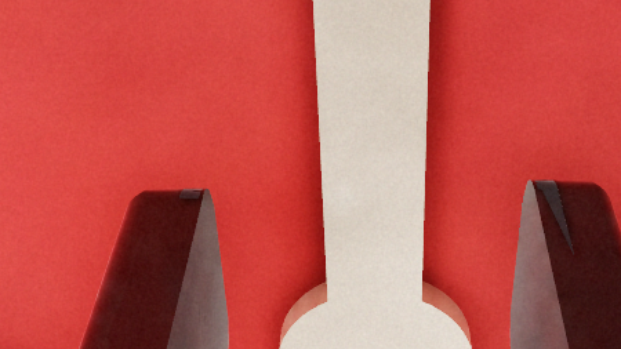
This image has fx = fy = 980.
Query: If the gripper moves 1.4 in in the direction it points, is it still short of the combination wrench, or not? Answer yes or no.
Result: No
